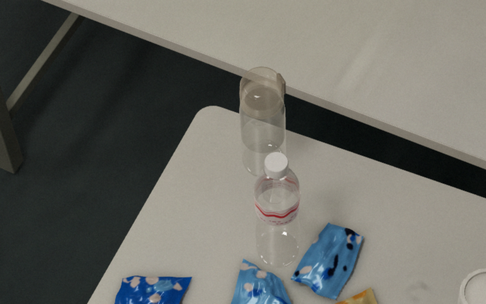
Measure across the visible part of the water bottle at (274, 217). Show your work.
Real span ~ 5.6 cm
Edges: (256, 218), (298, 216)
Span in the image = sqrt((298 - 256)**2 + (218 - 216)**2) = 42 px
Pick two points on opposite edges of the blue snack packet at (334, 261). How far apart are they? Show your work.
Real span ~ 6.7 cm
Edges: (309, 247), (351, 271)
Span in the image = sqrt((351 - 309)**2 + (271 - 247)**2) = 48 px
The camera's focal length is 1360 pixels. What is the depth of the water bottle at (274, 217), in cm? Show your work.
Depth = focal length * real span / span in the image = 1360 * 5.6 / 42 = 181.3 cm
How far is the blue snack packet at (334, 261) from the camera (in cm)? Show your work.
Depth = focal length * real span / span in the image = 1360 * 6.7 / 48 = 189.8 cm
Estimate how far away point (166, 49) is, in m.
3.042
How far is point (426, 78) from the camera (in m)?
2.058
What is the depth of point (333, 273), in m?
1.869
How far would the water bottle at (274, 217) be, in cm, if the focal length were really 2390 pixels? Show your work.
Depth = focal length * real span / span in the image = 2390 * 5.6 / 42 = 318.7 cm
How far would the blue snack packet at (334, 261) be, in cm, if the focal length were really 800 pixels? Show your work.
Depth = focal length * real span / span in the image = 800 * 6.7 / 48 = 111.7 cm
